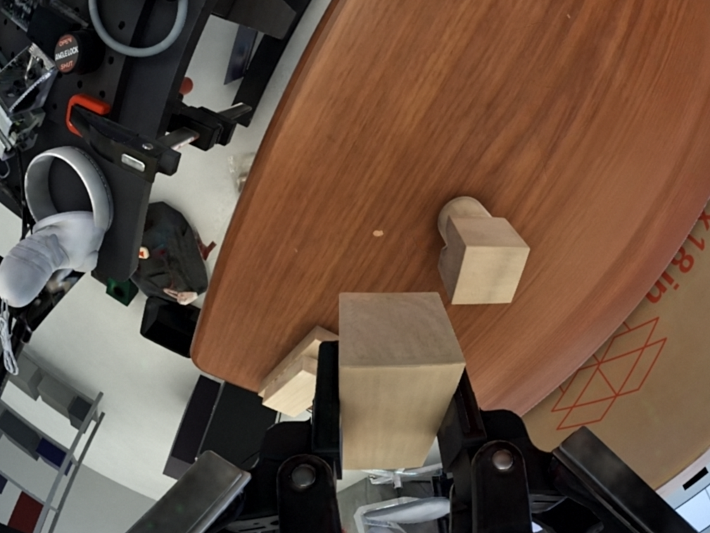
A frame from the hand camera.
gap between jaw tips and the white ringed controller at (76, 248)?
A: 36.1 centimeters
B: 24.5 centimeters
B

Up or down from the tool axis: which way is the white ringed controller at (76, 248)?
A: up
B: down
B

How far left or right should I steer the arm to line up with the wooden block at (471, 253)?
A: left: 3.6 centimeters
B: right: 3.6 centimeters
B

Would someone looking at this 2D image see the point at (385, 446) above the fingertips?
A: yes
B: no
B

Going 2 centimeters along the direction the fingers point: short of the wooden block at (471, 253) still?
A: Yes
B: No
A

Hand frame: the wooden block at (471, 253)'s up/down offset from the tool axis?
Up: 1.7 centimeters.

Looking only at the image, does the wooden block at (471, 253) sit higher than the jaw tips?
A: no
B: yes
B

